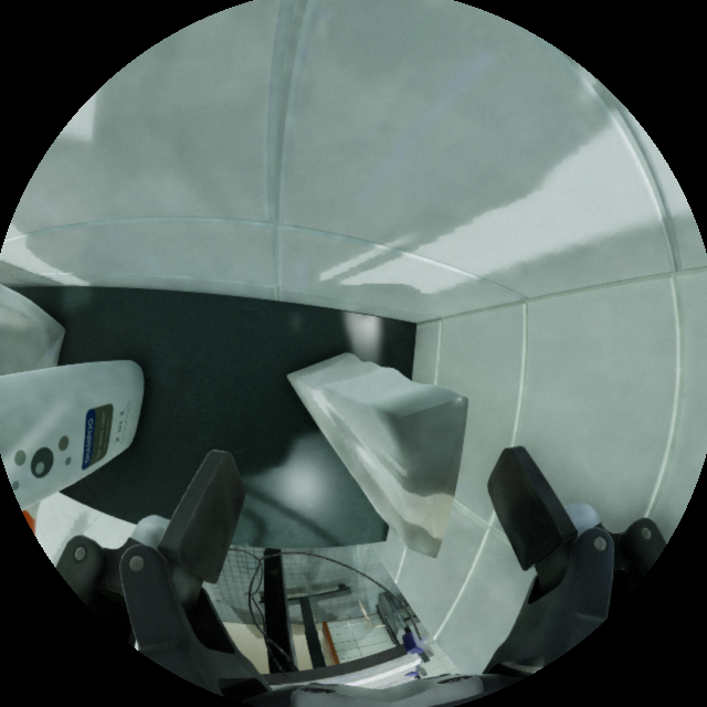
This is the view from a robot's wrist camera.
Which is farther from the spot the photo was taken from, the spot at pixel 166,320 or the spot at pixel 369,524?
the spot at pixel 369,524

Which is farther from the spot the photo was taken from, the spot at pixel 455,412 or the spot at pixel 265,463?
the spot at pixel 265,463

Which is farther from the spot the photo was taken from, the spot at pixel 268,84 or the spot at pixel 473,293?
the spot at pixel 473,293

Looking at this photo, what's the depth of the spot at pixel 248,519? Measure in mm.
162 millimeters

Estimate how far the spot at pixel 268,84 lies from the spot at pixel 265,463 in the physical scene. Measure in mm.
199 millimeters

